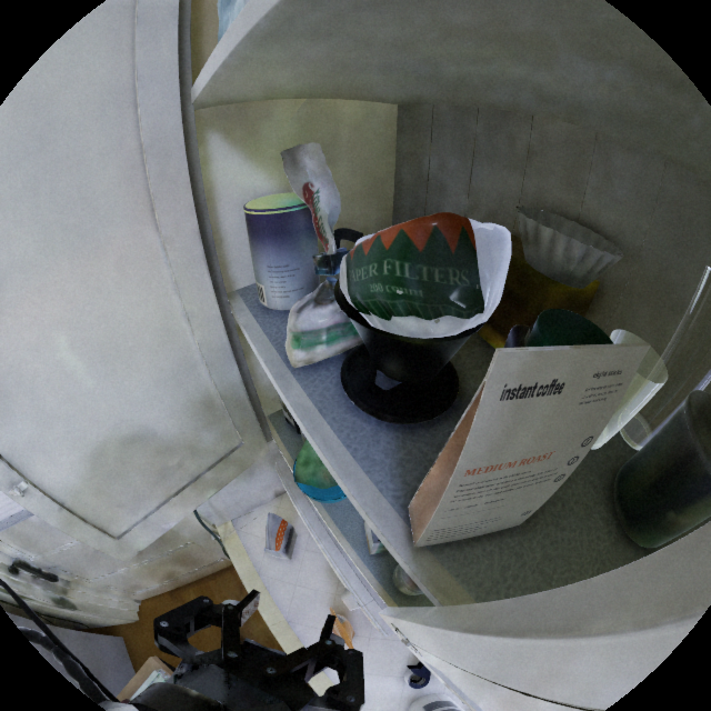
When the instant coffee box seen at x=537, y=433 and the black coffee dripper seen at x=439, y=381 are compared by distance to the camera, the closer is the instant coffee box.
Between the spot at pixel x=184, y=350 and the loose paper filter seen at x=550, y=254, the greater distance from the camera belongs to the spot at pixel x=184, y=350.
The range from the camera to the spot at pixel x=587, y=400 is 9.4 cm.
